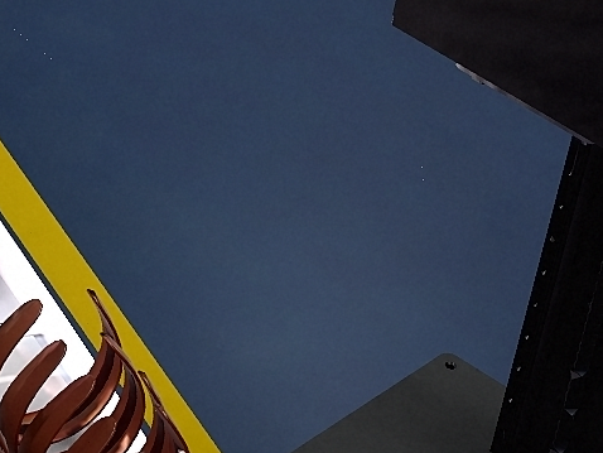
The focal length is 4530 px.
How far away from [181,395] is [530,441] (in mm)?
781

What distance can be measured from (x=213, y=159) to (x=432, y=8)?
1.635 metres

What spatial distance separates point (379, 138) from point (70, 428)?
1.846m

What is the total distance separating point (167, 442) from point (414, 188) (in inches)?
72.90

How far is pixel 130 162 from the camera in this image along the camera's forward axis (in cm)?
562.6

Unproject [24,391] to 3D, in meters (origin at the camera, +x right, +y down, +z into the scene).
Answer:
(-0.235, 0.140, 3.846)

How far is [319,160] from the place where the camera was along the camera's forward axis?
5.702 meters

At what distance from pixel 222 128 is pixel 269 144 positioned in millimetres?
64

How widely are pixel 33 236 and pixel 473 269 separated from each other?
0.548 metres

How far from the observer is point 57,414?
12.472 feet

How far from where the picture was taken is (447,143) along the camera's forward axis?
578.6cm

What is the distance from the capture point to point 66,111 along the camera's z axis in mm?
5690

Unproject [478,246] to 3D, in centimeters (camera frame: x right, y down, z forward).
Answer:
(21.9, 2.5, 561.3)

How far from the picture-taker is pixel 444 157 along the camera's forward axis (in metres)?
5.759

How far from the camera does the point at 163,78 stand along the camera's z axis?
5.789 meters

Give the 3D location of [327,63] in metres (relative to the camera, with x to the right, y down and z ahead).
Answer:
(0.034, -0.211, 5.885)

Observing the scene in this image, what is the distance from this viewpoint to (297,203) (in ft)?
18.430

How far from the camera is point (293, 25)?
594.4 centimetres
